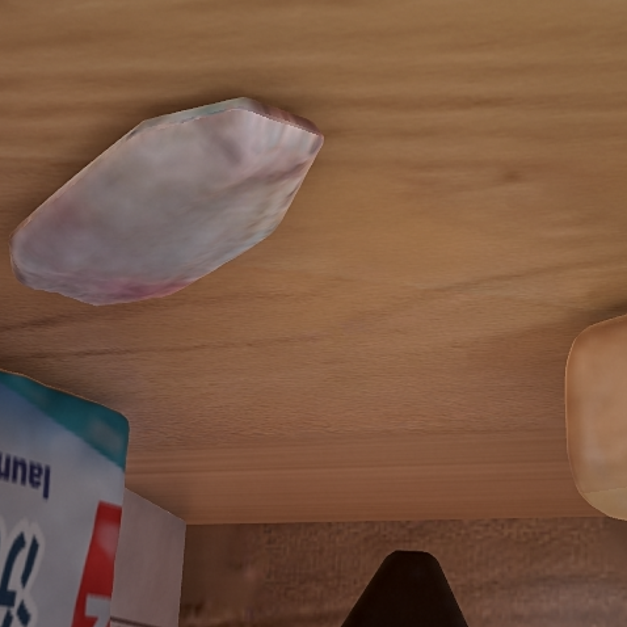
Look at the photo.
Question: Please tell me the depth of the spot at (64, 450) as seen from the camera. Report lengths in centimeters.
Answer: Along the camera's viewing axis, the spot at (64, 450) is 20.2 centimeters out.

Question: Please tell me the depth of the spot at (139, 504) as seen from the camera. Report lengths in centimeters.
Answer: Along the camera's viewing axis, the spot at (139, 504) is 31.6 centimeters out.

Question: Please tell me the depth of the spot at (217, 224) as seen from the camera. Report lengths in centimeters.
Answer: Along the camera's viewing axis, the spot at (217, 224) is 11.7 centimeters out.

